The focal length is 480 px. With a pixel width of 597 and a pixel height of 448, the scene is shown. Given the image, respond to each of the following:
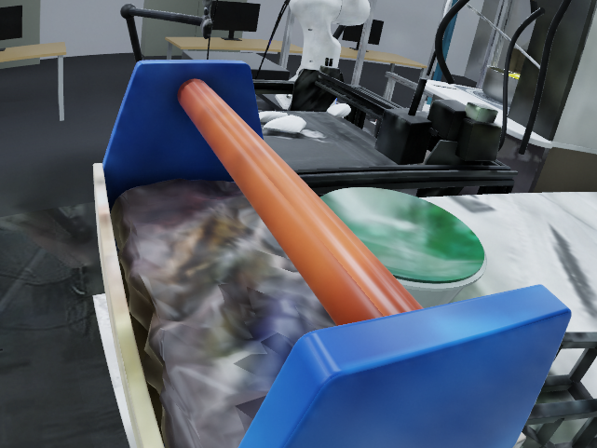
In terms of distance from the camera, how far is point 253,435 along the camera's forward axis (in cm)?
8.1

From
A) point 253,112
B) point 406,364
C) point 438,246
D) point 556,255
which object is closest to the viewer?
point 406,364

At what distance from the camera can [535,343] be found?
0.309 ft

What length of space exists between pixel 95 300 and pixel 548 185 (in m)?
0.90

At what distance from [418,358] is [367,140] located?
0.63 m

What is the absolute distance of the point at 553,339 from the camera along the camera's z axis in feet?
0.32

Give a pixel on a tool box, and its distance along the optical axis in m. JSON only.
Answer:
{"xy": [376, 419], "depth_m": 0.080}

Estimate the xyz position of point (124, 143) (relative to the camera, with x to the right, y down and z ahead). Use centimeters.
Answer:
(-10.1, -4.9, 26.6)

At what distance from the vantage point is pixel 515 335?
87mm

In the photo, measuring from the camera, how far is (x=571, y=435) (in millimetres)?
211

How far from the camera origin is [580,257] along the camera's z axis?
0.41 meters

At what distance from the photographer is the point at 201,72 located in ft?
0.87

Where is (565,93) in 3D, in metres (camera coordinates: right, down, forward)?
(0.375, -0.200, 0.596)

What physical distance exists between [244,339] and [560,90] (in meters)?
0.62

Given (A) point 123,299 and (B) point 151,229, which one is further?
(B) point 151,229

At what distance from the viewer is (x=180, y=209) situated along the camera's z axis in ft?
0.83

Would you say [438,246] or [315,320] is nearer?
[315,320]

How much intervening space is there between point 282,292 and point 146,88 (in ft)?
0.47
